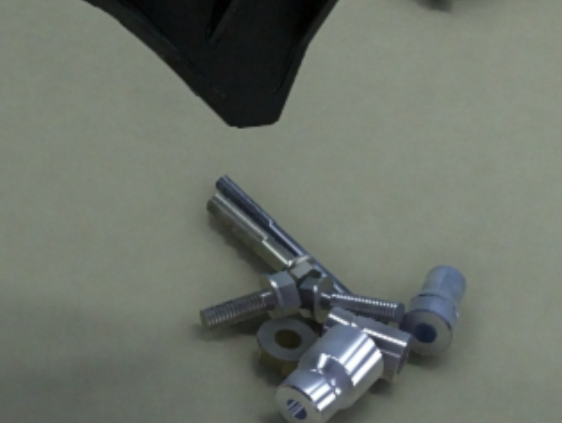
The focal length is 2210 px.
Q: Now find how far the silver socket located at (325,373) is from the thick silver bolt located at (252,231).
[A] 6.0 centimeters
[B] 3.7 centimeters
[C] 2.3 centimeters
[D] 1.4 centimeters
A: [A] 6.0 centimeters
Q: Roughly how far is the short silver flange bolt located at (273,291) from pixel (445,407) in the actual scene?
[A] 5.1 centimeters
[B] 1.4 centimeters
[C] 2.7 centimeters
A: [A] 5.1 centimeters
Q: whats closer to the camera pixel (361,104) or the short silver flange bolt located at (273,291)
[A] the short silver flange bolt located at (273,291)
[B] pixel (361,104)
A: [A] the short silver flange bolt located at (273,291)
